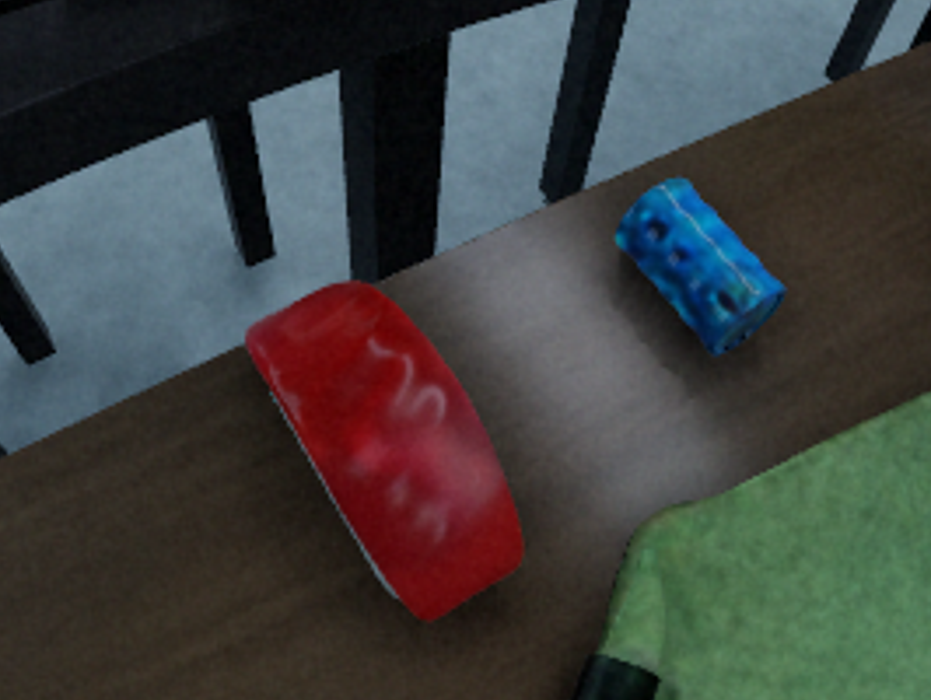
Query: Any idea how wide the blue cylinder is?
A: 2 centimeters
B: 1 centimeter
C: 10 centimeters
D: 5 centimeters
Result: A
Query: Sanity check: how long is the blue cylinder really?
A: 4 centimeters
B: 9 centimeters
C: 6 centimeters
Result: A
